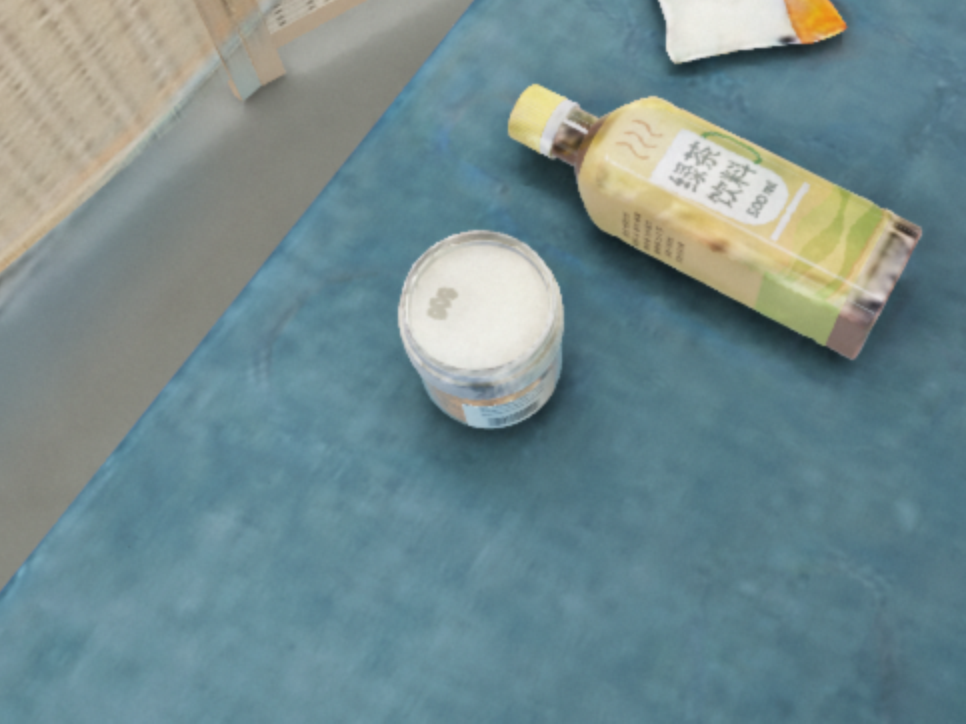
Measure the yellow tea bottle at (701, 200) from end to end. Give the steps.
Physical span: about 18.5 cm
Endpoints: (546, 123), (889, 294)
Apparent span = sqrt((889 - 546)^2 + (294 - 123)^2) = 383 px
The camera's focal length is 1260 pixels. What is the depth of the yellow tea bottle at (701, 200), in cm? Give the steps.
Depth = focal length * physical span / apparent span = 1260 * 18.5 / 383 = 60.9 cm
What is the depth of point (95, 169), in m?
1.41
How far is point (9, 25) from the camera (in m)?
1.18
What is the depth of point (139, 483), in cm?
58.7
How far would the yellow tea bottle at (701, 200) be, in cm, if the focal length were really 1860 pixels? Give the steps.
Depth = focal length * physical span / apparent span = 1860 * 18.5 / 383 = 89.8 cm
